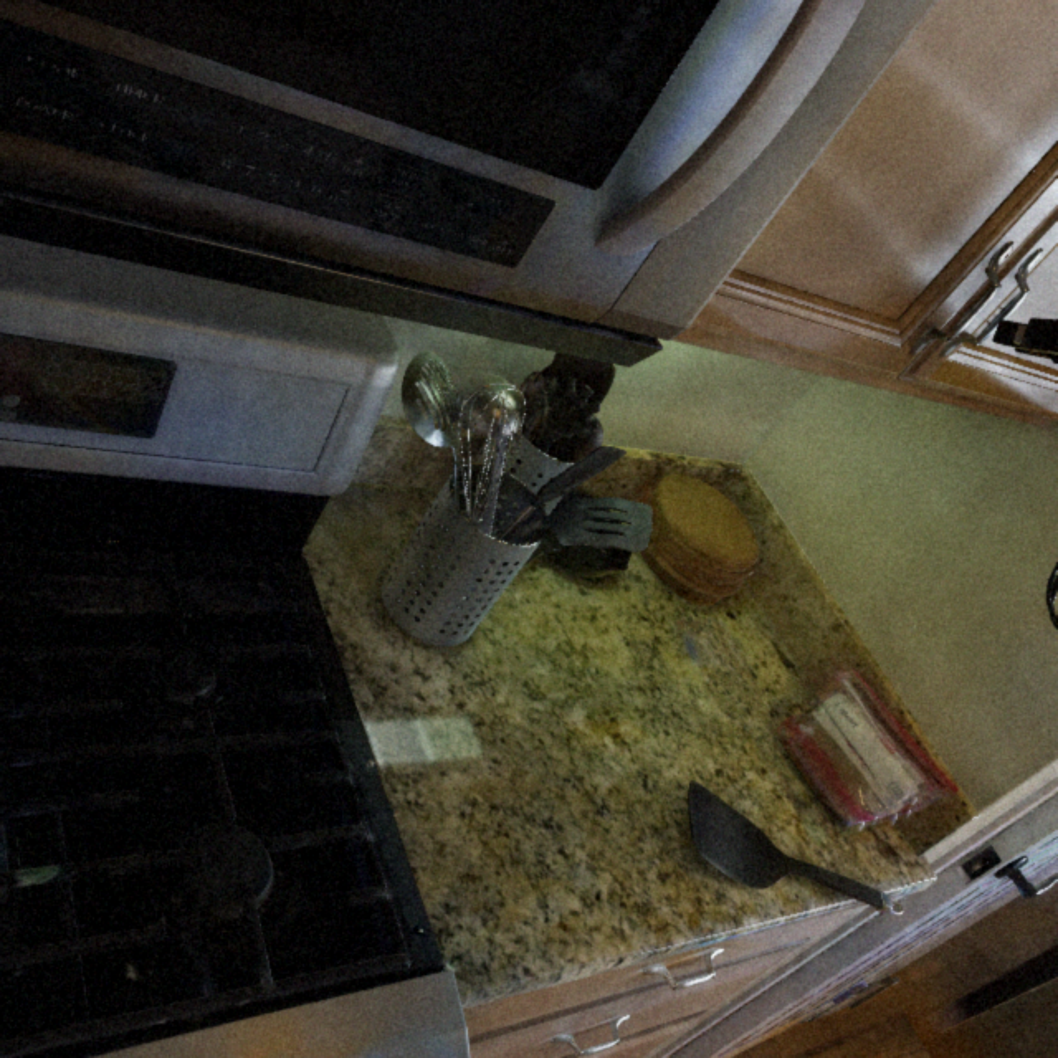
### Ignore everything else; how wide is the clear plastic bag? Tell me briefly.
About 18.2 cm.

